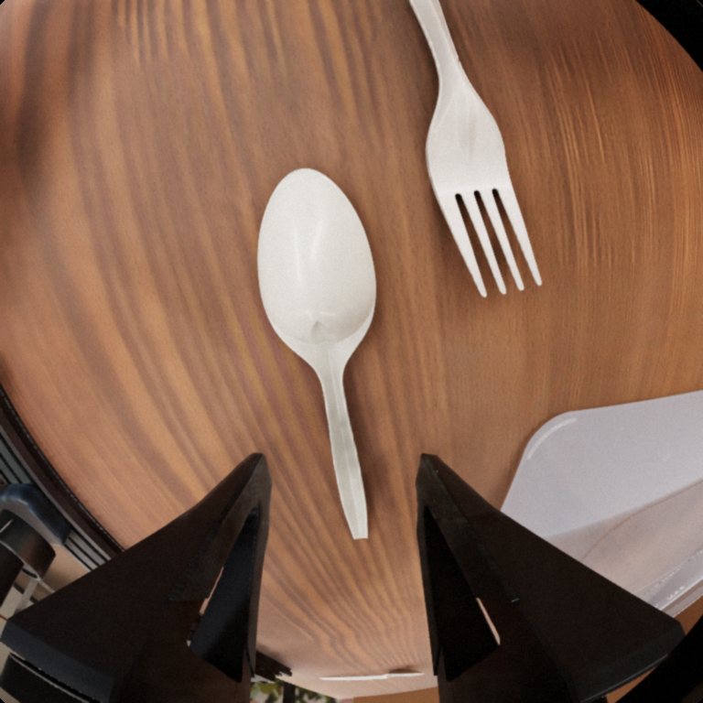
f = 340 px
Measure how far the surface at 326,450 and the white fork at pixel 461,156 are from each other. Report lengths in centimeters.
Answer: 12.0
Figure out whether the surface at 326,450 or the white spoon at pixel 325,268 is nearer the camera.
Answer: white spoon at pixel 325,268
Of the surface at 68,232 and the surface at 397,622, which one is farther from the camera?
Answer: surface at 397,622
